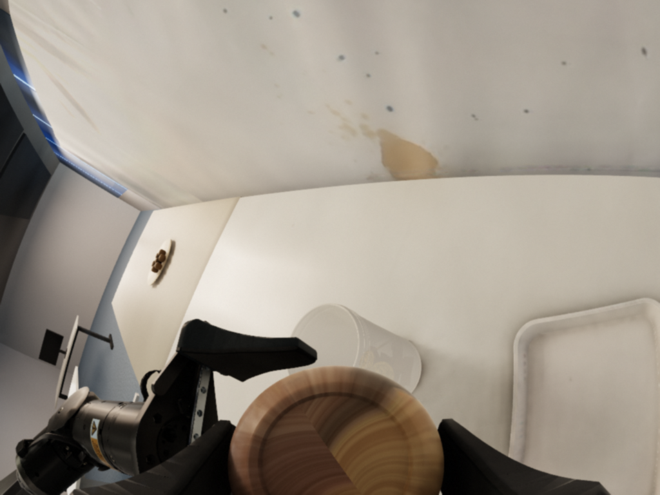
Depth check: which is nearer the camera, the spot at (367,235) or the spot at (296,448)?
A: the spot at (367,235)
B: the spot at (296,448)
B
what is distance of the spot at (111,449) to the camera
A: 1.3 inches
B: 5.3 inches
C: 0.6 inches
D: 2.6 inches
B
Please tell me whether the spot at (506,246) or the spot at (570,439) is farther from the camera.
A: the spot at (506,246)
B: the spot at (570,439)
A
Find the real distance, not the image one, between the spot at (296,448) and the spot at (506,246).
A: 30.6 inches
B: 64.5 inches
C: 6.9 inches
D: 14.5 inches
D
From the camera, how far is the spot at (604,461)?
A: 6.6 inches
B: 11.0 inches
A
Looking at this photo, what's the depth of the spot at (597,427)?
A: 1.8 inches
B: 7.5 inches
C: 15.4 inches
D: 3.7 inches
B
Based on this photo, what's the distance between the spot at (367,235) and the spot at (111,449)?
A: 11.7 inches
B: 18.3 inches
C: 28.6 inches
B
